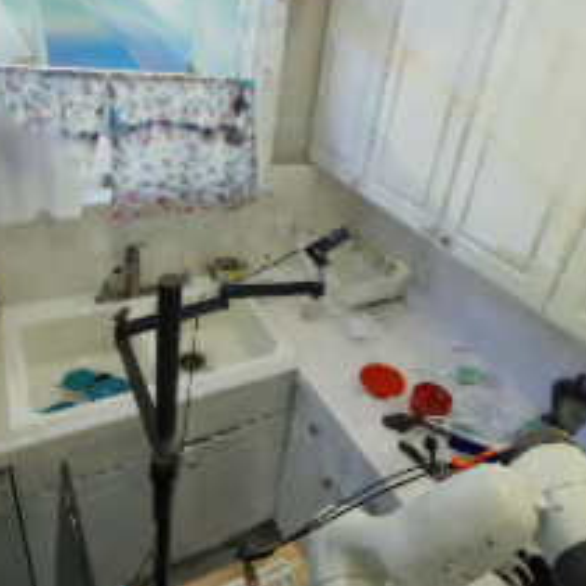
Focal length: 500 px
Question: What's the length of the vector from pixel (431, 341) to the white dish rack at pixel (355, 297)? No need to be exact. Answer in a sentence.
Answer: Measured in 3D, the distance from pixel (431, 341) to the white dish rack at pixel (355, 297) is 0.3 m.

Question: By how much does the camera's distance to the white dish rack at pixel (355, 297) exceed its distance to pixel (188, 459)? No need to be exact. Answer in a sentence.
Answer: The depth of the white dish rack at pixel (355, 297) minus the depth of pixel (188, 459) comes out to 0.3 m.

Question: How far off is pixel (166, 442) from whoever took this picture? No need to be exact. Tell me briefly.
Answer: Pixel (166, 442) is at a depth of 0.7 m.

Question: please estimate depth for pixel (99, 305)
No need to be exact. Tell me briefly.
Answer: The camera's distance to pixel (99, 305) comes out to 1.8 m.

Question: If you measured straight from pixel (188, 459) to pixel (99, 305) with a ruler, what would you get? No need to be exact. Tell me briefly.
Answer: Going straight from pixel (188, 459) to pixel (99, 305) covers 0.6 m.

